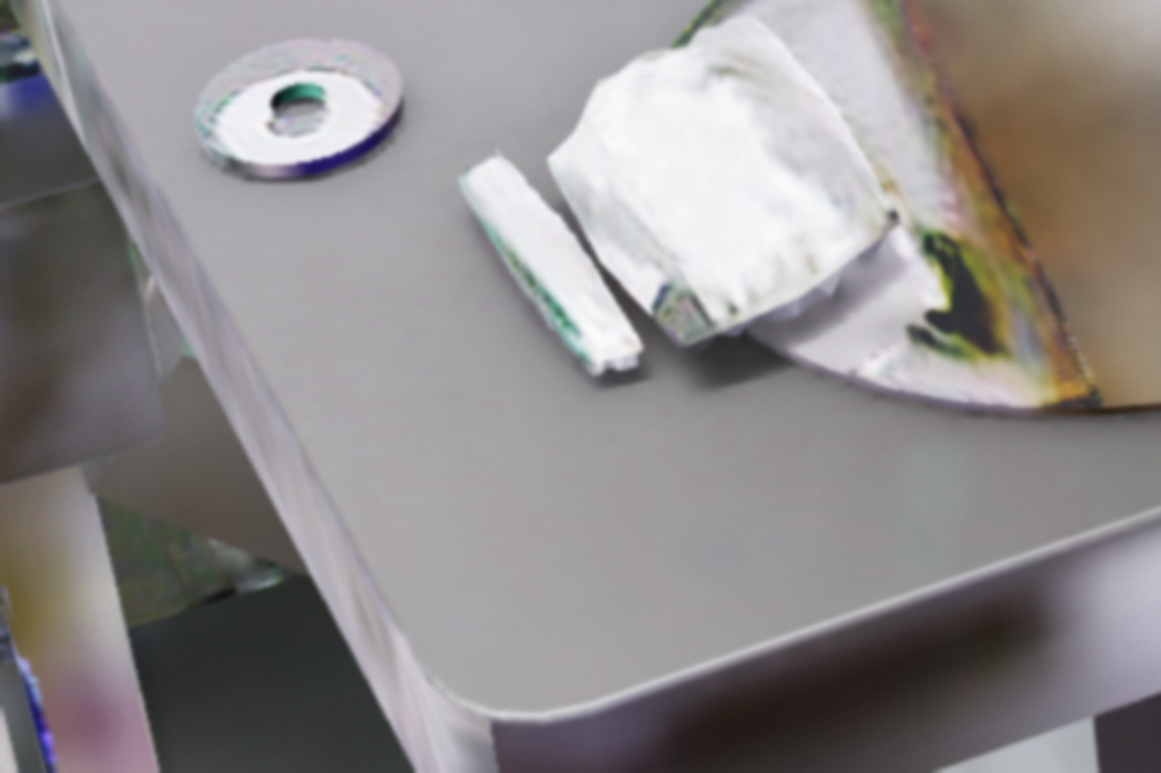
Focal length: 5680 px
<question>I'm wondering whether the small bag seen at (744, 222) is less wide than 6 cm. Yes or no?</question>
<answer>Yes.</answer>
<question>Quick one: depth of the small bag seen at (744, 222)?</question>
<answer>63.2 cm.</answer>
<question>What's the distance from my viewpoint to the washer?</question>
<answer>66.9 cm.</answer>
